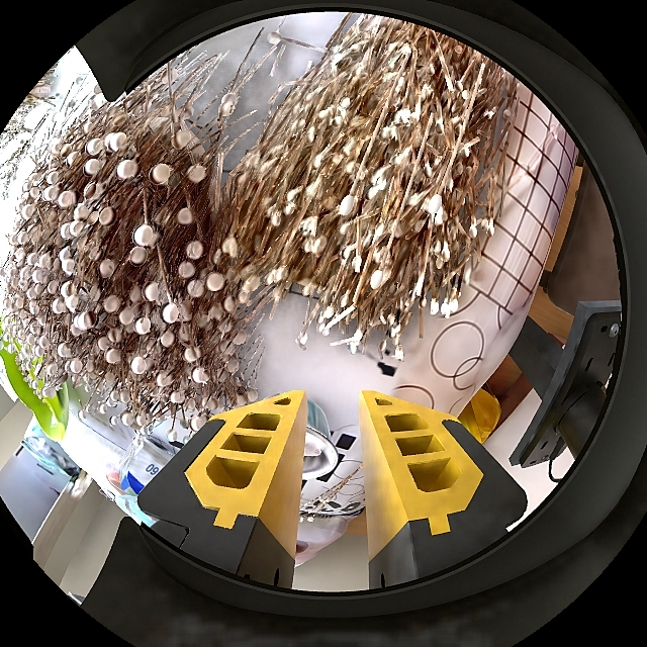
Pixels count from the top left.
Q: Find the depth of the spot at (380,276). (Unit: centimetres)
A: 10.9 cm.
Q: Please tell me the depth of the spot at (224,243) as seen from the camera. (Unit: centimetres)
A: 12.3 cm.
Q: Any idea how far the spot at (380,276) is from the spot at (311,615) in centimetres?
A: 11.1 cm.
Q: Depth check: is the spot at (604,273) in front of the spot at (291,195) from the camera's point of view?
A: No.
